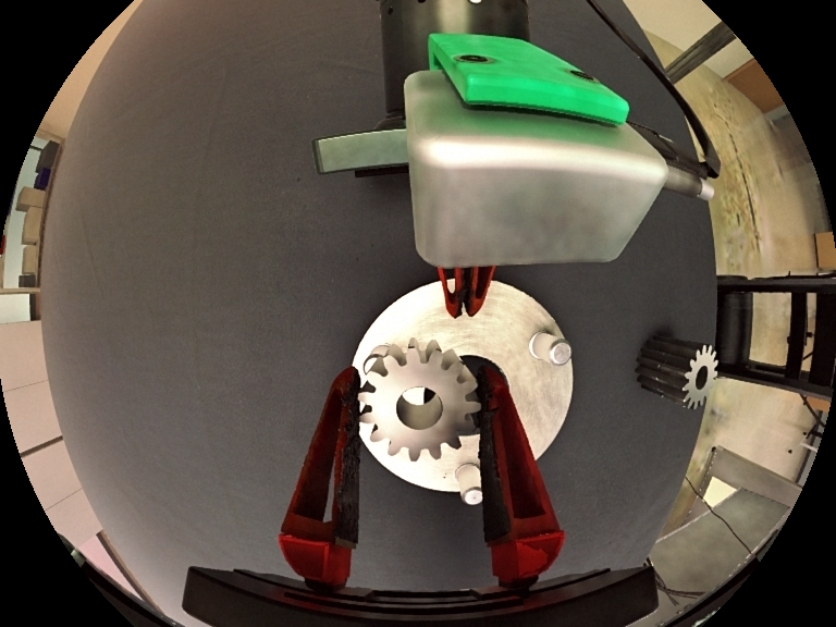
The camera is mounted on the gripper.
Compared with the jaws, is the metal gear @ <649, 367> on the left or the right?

Right.

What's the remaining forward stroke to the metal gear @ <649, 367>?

2.7 cm.

